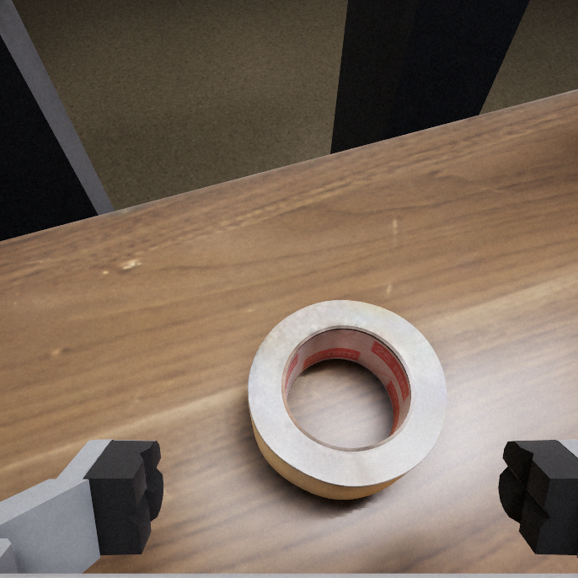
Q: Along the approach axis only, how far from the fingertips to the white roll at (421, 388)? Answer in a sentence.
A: The white roll at (421, 388) lies ahead of the gripper tips, along the gripper axis, by 4.6 centimetres.
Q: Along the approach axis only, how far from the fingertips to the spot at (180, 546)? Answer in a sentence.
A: The spot at (180, 546) lies ahead of the gripper tips, along the gripper axis, by 3.4 centimetres.
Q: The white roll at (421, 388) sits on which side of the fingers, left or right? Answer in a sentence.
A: Relative to the gripper, the white roll at (421, 388) is on the right.
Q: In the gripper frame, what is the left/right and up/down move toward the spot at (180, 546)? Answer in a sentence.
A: The in-plane displacement from the gripper axis to the spot at (180, 546) amounts to 4.7 centimetres left and 5.4 centimetres down.
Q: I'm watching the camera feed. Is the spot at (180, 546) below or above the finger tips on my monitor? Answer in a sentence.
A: The spot at (180, 546) appears below the finger tips in the shot.
